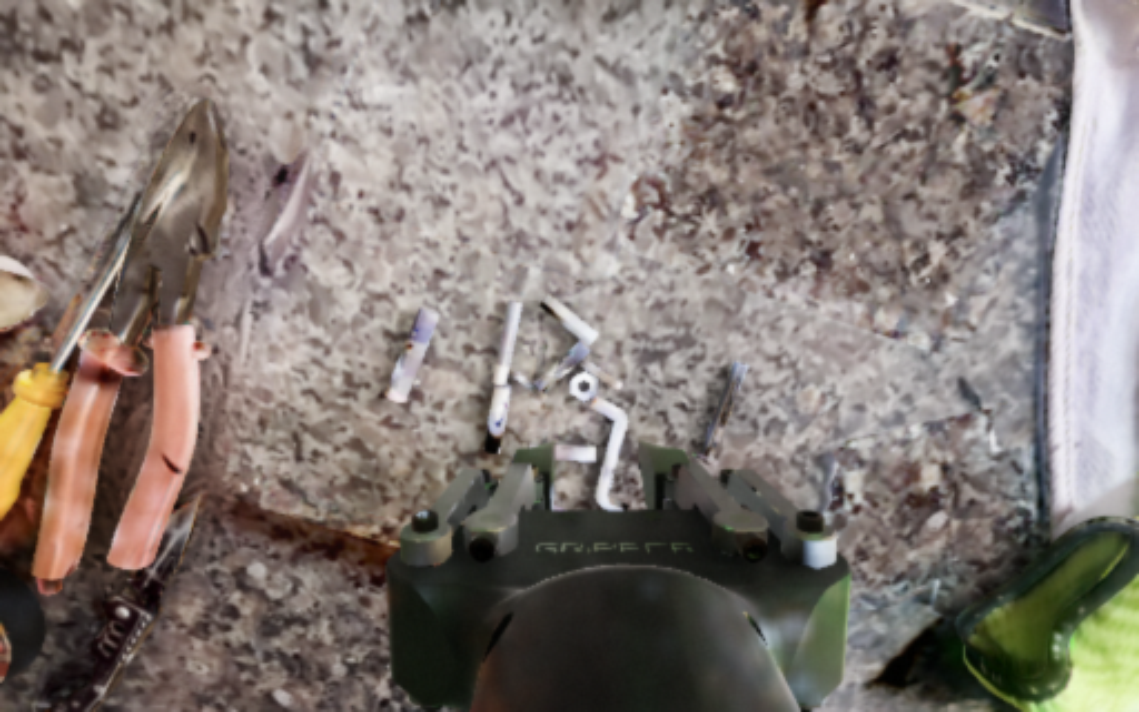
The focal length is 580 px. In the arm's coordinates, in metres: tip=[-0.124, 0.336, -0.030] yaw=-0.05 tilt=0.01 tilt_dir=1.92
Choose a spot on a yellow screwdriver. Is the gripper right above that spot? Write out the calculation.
Yellow screwdriver: at (25, 412)
Where the gripper would land: (592, 418)
Offset right in the image ≈ -0.258 m
Offset up in the image ≈ 0.008 m
Image right, in the arm's axes = (cos(yaw), sin(yaw)) = (cos(-0.05), sin(-0.05)) = (0.999, -0.050)
Image up, in the arm's axes = (-sin(yaw), cos(yaw)) = (0.050, 0.999)
Move = offset right × image right + offset up × image up = -0.258 × (0.999, -0.050) + 0.008 × (0.050, 0.999) = (-0.257, 0.021) m
Goal = tip + move = (-0.124, 0.336) + (-0.257, 0.021) = (-0.381, 0.357) m
Distance to move = √((-0.257)² + 0.021²) = 0.258 m
Lined up (within 0.02 m)? 0.258 ≥ 0.02, so no
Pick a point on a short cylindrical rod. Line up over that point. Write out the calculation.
Short cylindrical rod: at (405, 359)
Where the gripper would land: (592, 418)
Offset right in the image ≈ -0.085 m
Offset up in the image ≈ 0.031 m
Image right, in the arm's axes = (cos(yaw), sin(yaw)) = (cos(-0.05), sin(-0.05)) = (0.999, -0.050)
Image up, in the arm's axes = (-sin(yaw), cos(yaw)) = (0.050, 0.999)
Move = offset right × image right + offset up × image up = -0.085 × (0.999, -0.050) + 0.031 × (0.050, 0.999) = (-0.083, 0.035) m
Goal = tip + move = (-0.124, 0.336) + (-0.083, 0.035) = (-0.207, 0.371) m
Distance to move = √((-0.083)² + 0.035²) = 0.090 m
Lined up already (within 0.02 m)? 0.090 ≥ 0.02, so no
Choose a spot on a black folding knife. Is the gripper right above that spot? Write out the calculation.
Black folding knife: at (114, 641)
Where the gripper would land: (592, 418)
Offset right in the image ≈ -0.236 m
Offset up in the image ≈ -0.109 m
Image right, in the arm's axes = (cos(yaw), sin(yaw)) = (cos(-0.05), sin(-0.05)) = (0.999, -0.050)
Image up, in the arm's axes = (-sin(yaw), cos(yaw)) = (0.050, 0.999)
Move = offset right × image right + offset up × image up = -0.236 × (0.999, -0.050) + (-0.109) × (0.050, 0.999) = (-0.241, -0.097) m
Goal = tip + move = (-0.124, 0.336) + (-0.241, -0.097) = (-0.365, 0.239) m
Distance to move = √((-0.241)² + (-0.097)²) = 0.260 m
Lined up (within 0.02 m)? 0.260 ≥ 0.02, so no
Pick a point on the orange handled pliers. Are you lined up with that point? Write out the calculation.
Orange handled pliers: at (179, 248)
Where the gripper would land: (592, 418)
Offset right in the image ≈ -0.179 m
Offset up in the image ≈ 0.081 m
Image right, in the arm's axes = (cos(yaw), sin(yaw)) = (cos(-0.05), sin(-0.05)) = (0.999, -0.050)
Image up, in the arm's axes = (-sin(yaw), cos(yaw)) = (0.050, 0.999)
Move = offset right × image right + offset up × image up = -0.179 × (0.999, -0.050) + 0.081 × (0.050, 0.999) = (-0.175, 0.090) m
Goal = tip + move = (-0.124, 0.336) + (-0.175, 0.090) = (-0.299, 0.426) m
Distance to move = √((-0.175)² + 0.090²) = 0.197 m
Lined up (within 0.02 m)? 0.197 ≥ 0.02, so no
